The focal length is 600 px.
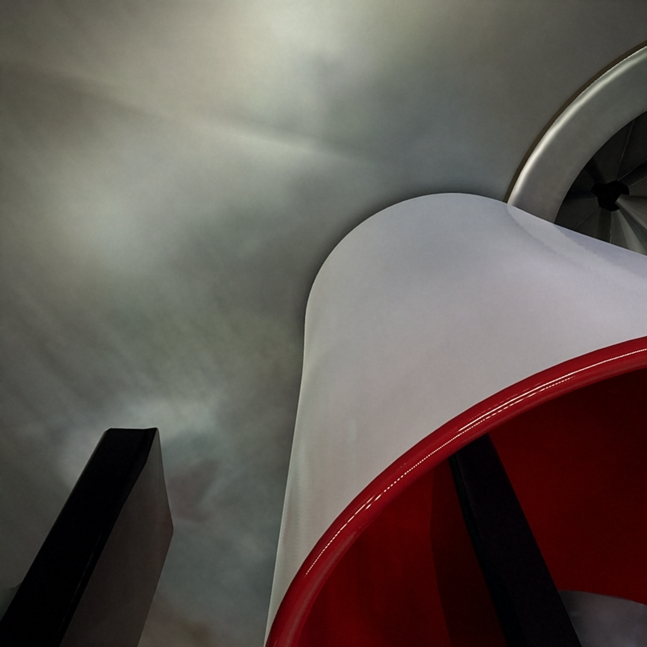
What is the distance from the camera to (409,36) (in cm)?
14.2

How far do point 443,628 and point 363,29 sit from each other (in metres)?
0.13

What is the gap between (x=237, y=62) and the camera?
0.467 ft

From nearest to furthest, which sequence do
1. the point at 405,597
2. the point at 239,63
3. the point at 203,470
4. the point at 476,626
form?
the point at 476,626, the point at 405,597, the point at 239,63, the point at 203,470

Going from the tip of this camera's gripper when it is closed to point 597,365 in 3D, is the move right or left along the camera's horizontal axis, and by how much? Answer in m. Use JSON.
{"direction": "right", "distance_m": 0.027}

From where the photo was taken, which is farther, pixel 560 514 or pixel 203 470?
pixel 203 470

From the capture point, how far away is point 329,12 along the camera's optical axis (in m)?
0.14

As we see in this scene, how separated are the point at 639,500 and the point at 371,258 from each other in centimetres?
7.5

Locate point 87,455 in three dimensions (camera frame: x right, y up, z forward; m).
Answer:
(-0.072, -0.040, 0.183)

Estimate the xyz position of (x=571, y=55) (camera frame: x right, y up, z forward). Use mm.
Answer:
(60, 65, 145)

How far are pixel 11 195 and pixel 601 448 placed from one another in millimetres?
157

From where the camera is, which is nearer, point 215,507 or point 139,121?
point 139,121

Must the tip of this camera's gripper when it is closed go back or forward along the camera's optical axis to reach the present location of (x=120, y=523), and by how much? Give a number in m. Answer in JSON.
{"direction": "back", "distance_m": 0.021}

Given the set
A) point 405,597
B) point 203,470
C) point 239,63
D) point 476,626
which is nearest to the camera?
point 476,626

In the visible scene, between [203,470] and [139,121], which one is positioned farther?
[203,470]

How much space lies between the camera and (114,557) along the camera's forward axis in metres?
0.07

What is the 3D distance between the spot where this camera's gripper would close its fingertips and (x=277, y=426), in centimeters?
9.4

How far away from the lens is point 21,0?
13.5cm

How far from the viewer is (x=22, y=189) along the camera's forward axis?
5.97 inches

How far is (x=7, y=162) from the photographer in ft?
0.49

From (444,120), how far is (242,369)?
88mm

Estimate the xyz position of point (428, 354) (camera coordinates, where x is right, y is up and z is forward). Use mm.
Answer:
(12, -4, 68)

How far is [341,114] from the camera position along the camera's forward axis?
0.15 meters

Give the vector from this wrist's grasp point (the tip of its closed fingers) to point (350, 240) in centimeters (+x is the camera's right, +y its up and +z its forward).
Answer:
(1.0, 4.3, 5.7)

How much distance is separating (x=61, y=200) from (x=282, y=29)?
0.07m

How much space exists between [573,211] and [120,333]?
0.523ft

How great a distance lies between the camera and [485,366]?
59 millimetres
